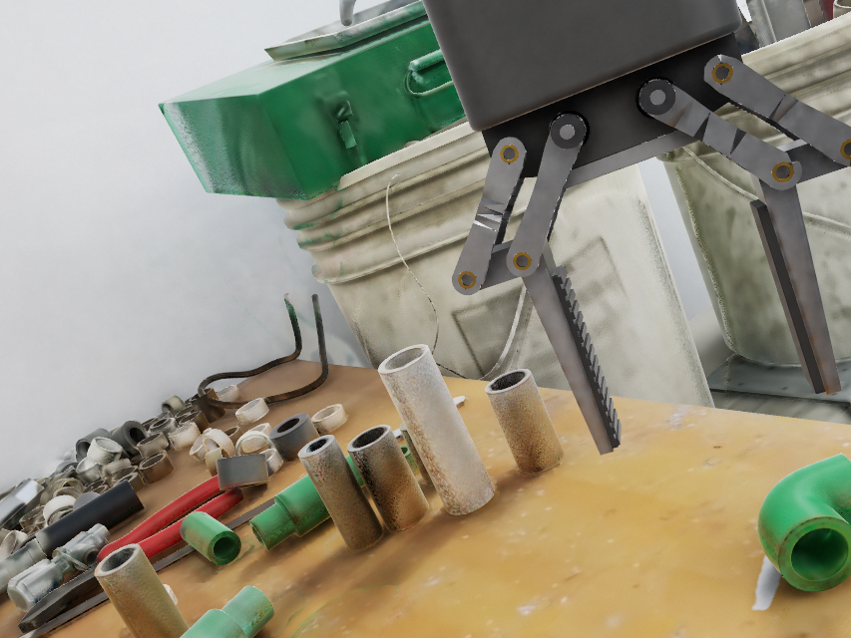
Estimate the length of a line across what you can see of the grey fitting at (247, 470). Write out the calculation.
Real size ≈ 3.3 cm
Edges: (217, 475), (267, 467)
Size in pixels = √((267 - 217)² + (475 - 467)²) = 51 px
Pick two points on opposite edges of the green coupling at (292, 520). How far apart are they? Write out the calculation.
Real size ≈ 2.8 cm
Edges: (275, 495), (302, 536)
Size in pixels = √((302 - 275)² + (536 - 495)²) = 49 px
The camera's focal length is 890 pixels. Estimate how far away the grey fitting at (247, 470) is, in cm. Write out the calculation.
Distance = focal length × real size / size in pixels = 890 × 3.3 / 51 = 57.6 cm
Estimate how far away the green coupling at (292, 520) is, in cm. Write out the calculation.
Distance = focal length × real size / size in pixels = 890 × 2.8 / 49 = 50.9 cm
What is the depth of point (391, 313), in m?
0.732
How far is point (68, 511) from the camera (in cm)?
69.1
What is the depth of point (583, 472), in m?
0.441
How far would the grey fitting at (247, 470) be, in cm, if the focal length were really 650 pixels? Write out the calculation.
Distance = focal length × real size / size in pixels = 650 × 3.3 / 51 = 42.1 cm
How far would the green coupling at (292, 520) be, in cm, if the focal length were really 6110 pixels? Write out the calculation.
Distance = focal length × real size / size in pixels = 6110 × 2.8 / 49 = 349.1 cm
